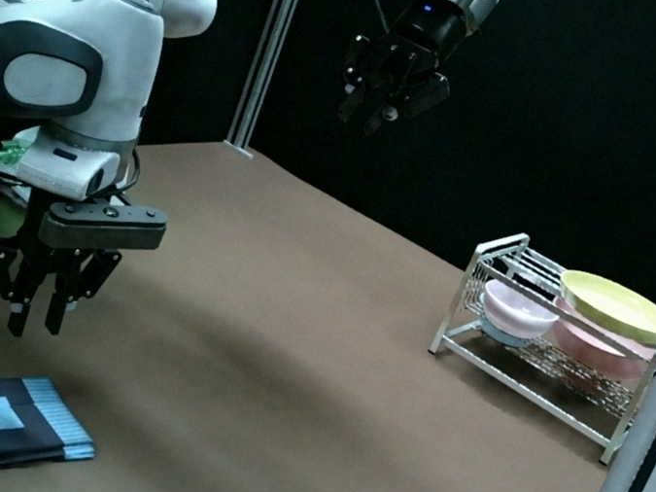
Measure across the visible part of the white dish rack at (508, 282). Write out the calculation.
Physical size ≈ 31.0 cm
Edges: (460, 282), (640, 399)
Size in pixels = √((640 − 460)² + (399 − 282)²) = 215 px
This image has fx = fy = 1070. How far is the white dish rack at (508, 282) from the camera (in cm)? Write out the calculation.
Distance = focal length × physical size ÷ size in pixels = 1070 × 31.0 ÷ 215 = 154.3 cm
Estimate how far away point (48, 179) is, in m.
0.95
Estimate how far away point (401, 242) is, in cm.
207.6
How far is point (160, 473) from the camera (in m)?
1.12
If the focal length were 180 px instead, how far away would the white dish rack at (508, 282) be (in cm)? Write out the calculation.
Distance = focal length × physical size ÷ size in pixels = 180 × 31.0 ÷ 215 = 26.0 cm
